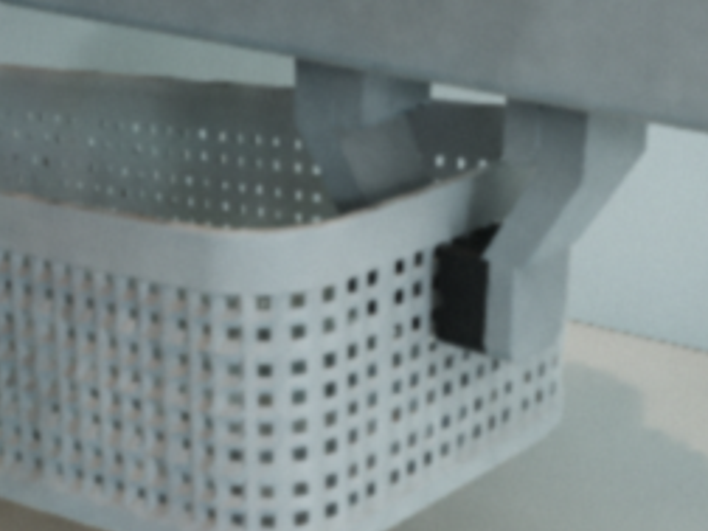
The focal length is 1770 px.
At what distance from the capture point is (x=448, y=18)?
26.6 cm

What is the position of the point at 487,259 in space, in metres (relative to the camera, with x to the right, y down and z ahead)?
(0.021, -0.001, 0.285)

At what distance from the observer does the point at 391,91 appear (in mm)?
296

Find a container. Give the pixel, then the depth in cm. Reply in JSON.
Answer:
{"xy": [88, 380], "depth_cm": 29.6}

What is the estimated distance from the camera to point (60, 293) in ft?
0.97

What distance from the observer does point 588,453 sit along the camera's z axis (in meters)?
0.39

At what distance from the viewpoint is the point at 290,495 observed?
11.15 inches

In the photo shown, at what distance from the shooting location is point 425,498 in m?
0.31

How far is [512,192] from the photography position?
30.7 cm

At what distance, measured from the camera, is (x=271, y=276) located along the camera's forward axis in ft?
0.88
